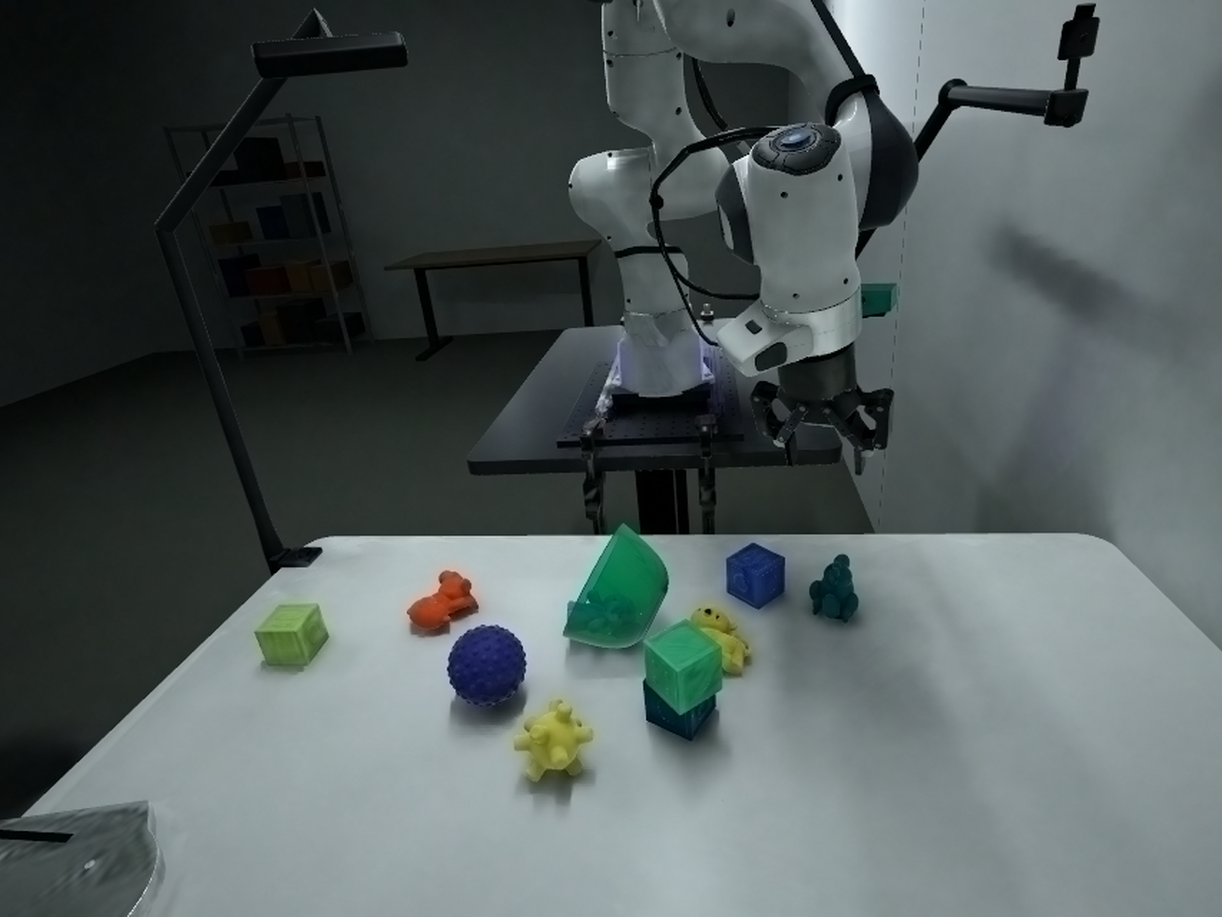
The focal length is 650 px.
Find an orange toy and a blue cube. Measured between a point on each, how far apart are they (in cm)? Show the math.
Orange toy: pixel (446, 601), depth ≈ 84.9 cm
Blue cube: pixel (755, 586), depth ≈ 81.0 cm
Offset in the image plane ≈ 39.8 cm
Depth offset = 84.9 - 81.0 = 3.9 cm
Straight-line distance = √(offset in the image plane² + depth offset²) = √(39.8² + 3.9²) = 40.0 cm
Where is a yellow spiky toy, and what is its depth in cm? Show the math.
Pixel: (547, 748)
Edge pixels: (525, 772), (579, 719)
Size in pixels = √((579 - 525)² + (772 - 719)²) = 76 px
Physical size ≈ 7.1 cm
Distance from the camera = focal length × physical size / size in pixels = 650 × 7.1 / 76 = 60.7 cm
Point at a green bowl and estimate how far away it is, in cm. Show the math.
Pixel: (635, 578)
Edge pixels: (597, 646), (647, 544)
Size in pixels = √((647 - 597)² + (646 - 544)²) = 114 px
Physical size ≈ 12.8 cm
Distance from the camera = focal length × physical size / size in pixels = 650 × 12.8 / 114 = 73.0 cm
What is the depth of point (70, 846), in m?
0.58
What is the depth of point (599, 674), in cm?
74.3
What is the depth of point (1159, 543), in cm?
79.6
